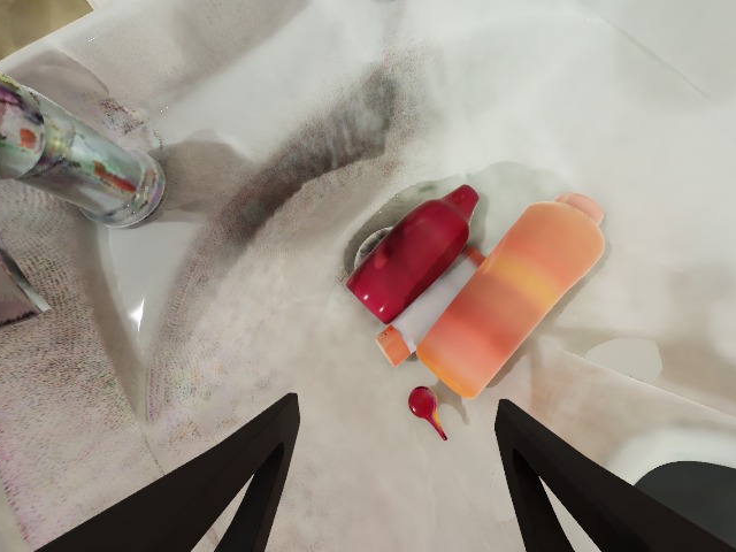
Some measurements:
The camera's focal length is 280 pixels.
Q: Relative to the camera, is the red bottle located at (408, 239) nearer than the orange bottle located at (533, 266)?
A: no
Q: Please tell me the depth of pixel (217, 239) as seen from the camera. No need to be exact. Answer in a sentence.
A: As far as I can tell, pixel (217, 239) is 8 inches from the camera.
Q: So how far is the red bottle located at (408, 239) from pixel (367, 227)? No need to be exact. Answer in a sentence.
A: The red bottle located at (408, 239) and pixel (367, 227) are 4 inches apart.
